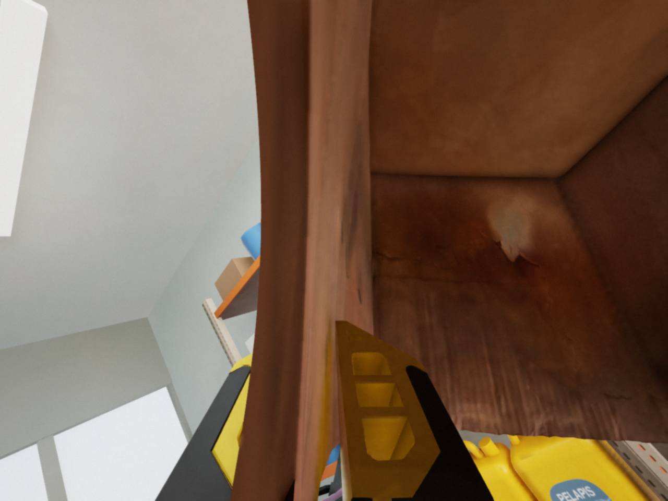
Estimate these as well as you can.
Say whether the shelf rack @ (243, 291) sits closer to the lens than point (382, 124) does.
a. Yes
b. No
b
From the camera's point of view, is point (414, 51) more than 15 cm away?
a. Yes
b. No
a
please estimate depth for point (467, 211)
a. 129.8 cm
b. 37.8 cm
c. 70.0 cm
b
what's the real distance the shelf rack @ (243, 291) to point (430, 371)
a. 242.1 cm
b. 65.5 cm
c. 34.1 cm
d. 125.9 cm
d
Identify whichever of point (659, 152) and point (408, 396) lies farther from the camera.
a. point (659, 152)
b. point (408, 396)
a
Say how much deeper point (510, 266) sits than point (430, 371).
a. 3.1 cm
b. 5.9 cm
b
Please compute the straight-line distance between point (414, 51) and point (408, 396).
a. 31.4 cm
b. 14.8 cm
a
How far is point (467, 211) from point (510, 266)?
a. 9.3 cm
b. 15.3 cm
a
